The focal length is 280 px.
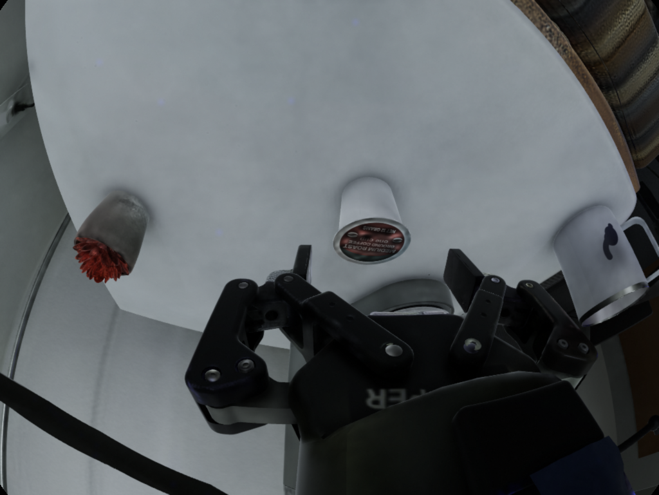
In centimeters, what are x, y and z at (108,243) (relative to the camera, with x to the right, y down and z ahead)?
(-16.6, -0.3, 16.4)

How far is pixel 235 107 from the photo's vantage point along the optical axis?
0.145 meters

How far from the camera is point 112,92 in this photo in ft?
0.401

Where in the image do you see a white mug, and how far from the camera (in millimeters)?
(598, 246), 176 millimeters

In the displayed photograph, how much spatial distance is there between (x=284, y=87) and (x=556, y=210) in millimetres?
258

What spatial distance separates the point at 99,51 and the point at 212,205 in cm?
14.8

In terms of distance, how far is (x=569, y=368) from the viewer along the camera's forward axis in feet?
0.217

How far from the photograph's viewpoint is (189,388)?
6.2cm

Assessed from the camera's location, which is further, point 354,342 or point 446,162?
point 446,162

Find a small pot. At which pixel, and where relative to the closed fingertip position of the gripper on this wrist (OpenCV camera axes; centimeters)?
(108,254), offset (-20.5, 0.3, 0.1)

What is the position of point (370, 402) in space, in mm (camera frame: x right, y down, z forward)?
(10, 39, 63)

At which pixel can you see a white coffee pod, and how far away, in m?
[372, 201], 0.171 m

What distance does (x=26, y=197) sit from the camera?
391mm

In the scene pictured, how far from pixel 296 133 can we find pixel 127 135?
0.123 meters

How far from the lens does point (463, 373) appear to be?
2.72 inches

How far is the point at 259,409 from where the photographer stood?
0.067 meters

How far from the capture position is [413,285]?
294 mm

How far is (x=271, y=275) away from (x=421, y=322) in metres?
0.071

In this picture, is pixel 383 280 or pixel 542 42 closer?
pixel 542 42

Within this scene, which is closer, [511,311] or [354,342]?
[354,342]
